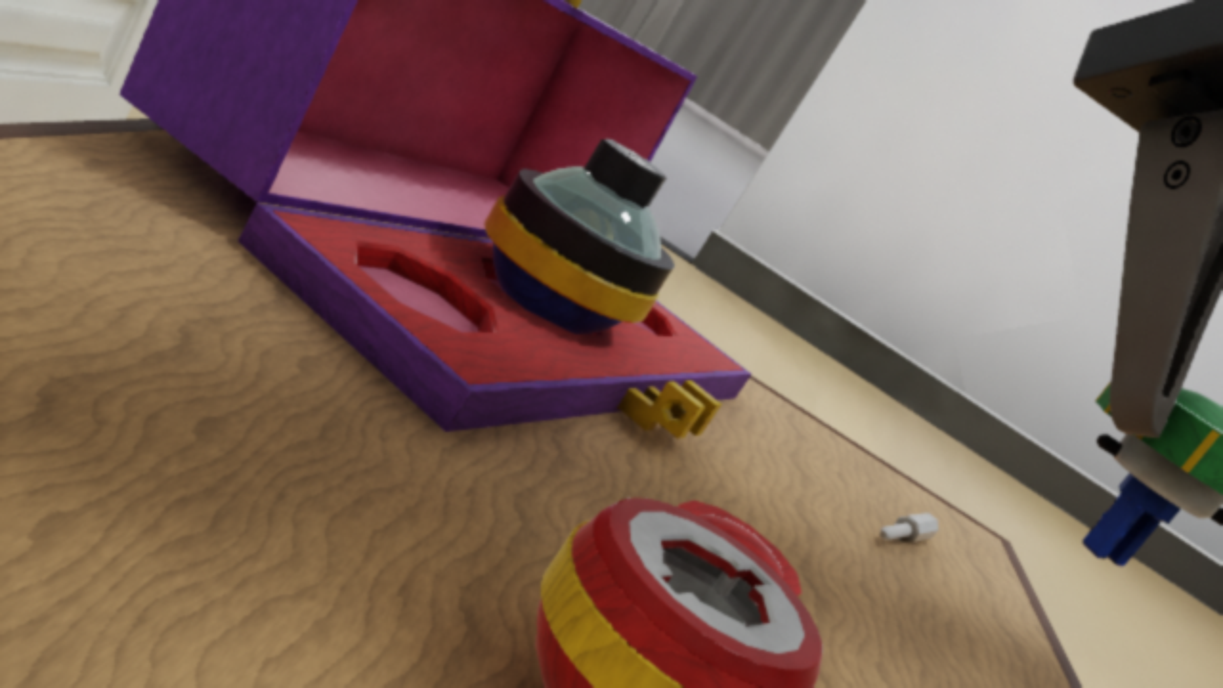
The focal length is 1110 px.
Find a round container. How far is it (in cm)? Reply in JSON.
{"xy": [522, 278], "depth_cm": 44.9}
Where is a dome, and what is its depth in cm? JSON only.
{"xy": [558, 205], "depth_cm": 44.5}
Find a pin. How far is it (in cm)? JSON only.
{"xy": [920, 522], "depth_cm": 52.0}
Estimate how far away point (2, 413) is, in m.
0.237
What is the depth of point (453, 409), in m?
0.348
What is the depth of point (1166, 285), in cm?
24.8
